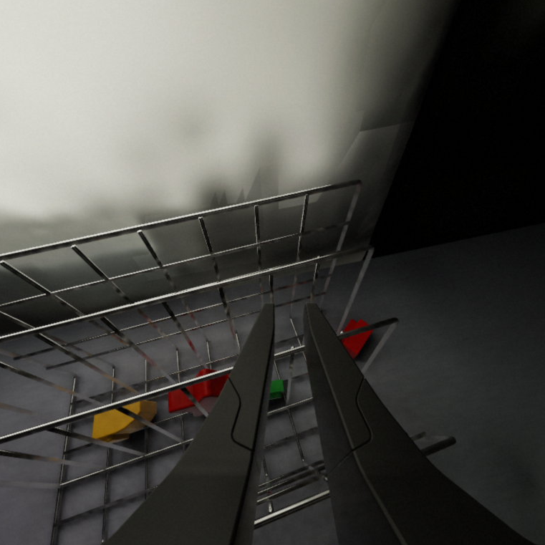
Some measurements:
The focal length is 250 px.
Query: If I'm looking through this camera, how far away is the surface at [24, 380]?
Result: approximately 22.6 cm
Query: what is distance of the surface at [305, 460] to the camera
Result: approximately 19.4 cm
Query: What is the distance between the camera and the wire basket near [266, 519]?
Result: approximately 10.1 cm
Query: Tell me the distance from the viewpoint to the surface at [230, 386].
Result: approximately 6.8 cm
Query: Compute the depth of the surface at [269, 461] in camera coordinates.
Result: approximately 19.3 cm
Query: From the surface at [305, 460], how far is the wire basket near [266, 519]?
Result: approximately 10.7 cm
